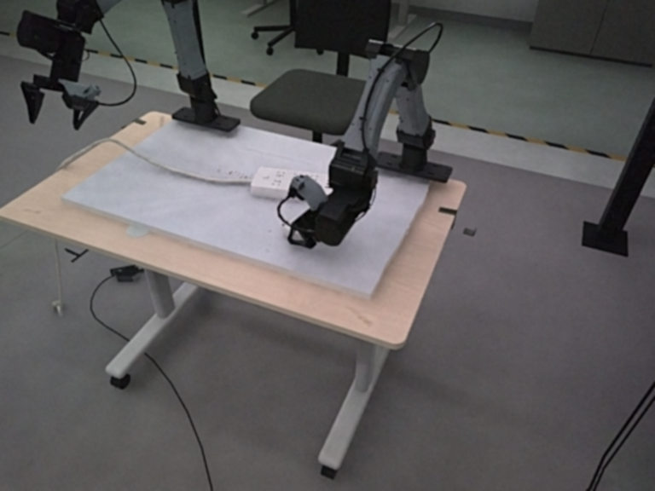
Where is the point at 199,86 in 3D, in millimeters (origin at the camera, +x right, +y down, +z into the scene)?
(-346, -429, 1421)

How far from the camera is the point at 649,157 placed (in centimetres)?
195.9

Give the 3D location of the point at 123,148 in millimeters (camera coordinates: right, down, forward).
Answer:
(-571, -270, 1473)

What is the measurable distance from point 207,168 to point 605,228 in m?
1.69

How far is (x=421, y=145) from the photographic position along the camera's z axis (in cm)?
125.6

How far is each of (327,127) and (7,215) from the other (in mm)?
1186

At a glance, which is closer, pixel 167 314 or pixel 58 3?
pixel 58 3

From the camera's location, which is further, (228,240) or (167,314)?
(167,314)

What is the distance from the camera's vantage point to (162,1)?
1290mm

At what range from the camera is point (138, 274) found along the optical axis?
6.544 feet

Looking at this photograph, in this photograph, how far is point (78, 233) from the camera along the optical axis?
1180 mm

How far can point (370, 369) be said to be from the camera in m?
1.48

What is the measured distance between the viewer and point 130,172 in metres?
1.35

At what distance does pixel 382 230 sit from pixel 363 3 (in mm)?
1440

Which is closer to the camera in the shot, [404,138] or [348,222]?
[348,222]

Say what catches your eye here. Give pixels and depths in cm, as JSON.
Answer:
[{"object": "white power strip cord", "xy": [240, 181], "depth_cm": 130.6}]

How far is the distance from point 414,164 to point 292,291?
1.602ft

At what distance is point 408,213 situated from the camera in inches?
48.77
